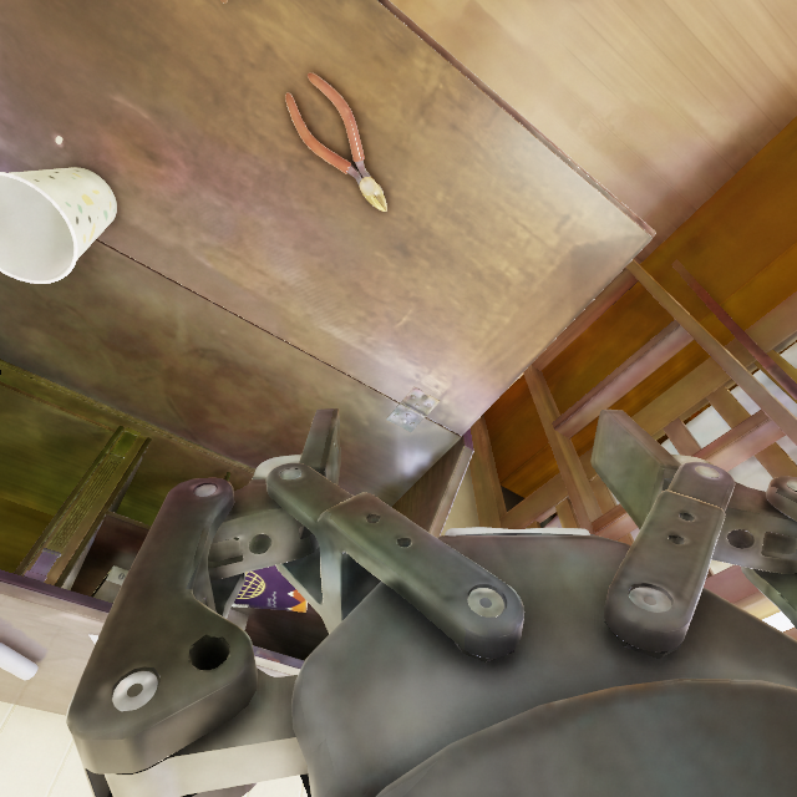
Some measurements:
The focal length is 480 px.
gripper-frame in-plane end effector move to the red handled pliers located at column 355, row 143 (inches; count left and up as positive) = +2.1, +4.6
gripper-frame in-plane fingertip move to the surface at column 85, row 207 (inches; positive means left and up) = +11.4, +2.5
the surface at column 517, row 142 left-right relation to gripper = right
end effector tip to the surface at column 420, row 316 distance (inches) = 16.0
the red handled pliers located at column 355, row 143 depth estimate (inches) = 17.8
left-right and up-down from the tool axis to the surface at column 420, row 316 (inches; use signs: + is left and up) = -0.6, -2.3
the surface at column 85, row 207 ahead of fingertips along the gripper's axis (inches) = 12.1
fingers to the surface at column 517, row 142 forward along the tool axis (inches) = 14.2
